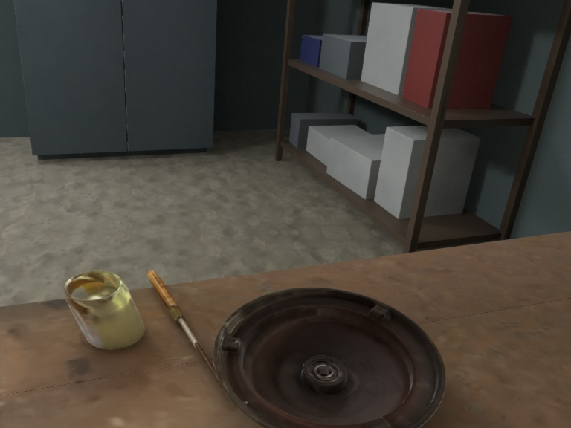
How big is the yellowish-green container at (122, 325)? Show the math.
Real span ≈ 9.5 cm
Edge pixels: (85, 272), (123, 347)
Span in pixels = √((123 - 85)² + (347 - 272)²) = 84 px
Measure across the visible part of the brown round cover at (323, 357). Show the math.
Real span ≈ 22.3 cm
Edge pixels: (212, 357), (441, 357)
Span in pixels = 441 - 212 = 229 px
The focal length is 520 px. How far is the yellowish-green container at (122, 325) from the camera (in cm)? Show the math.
Depth = focal length · real span / span in pixels = 520 · 9.5 / 84 = 58.8 cm
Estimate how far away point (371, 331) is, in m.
0.57
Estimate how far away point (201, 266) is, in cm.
173.8
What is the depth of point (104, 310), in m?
0.54
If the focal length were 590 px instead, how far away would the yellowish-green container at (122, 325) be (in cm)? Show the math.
Depth = focal length · real span / span in pixels = 590 · 9.5 / 84 = 66.7 cm
